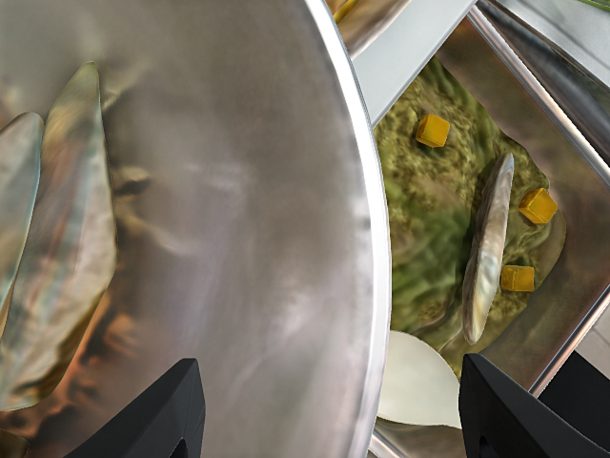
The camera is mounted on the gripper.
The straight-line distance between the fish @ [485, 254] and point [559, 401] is 32 in.
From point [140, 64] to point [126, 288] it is 3 in.
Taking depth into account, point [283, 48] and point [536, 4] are 15 in apart.
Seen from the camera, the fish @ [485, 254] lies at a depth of 14 in.
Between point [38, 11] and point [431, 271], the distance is 10 in.
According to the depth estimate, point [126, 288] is 8 in from the camera.
